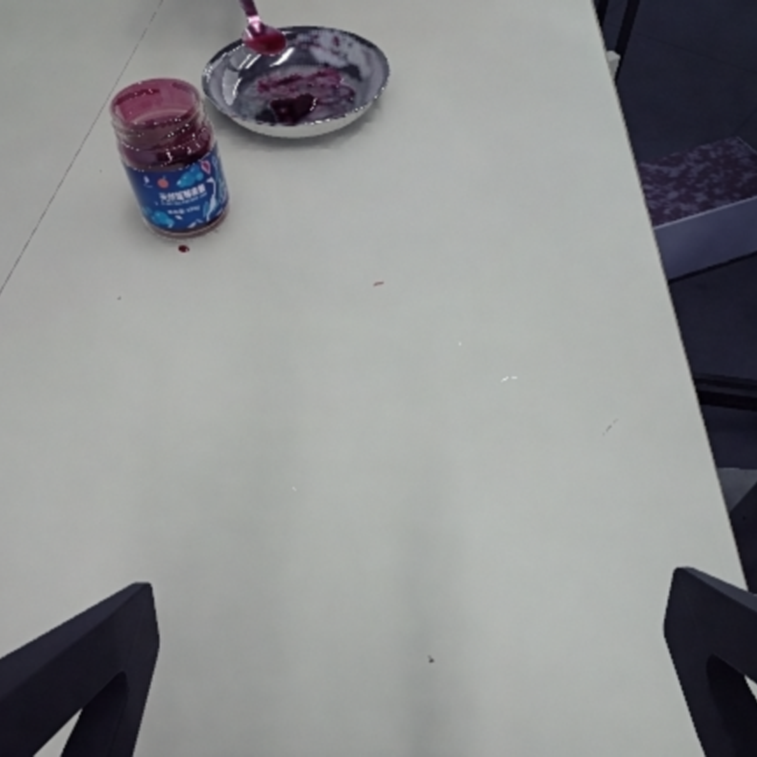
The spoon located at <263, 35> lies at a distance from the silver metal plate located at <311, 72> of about 0.073 m.
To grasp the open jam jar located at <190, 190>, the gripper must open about 0.057 m.
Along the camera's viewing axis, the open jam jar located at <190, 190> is 0.400 m out.
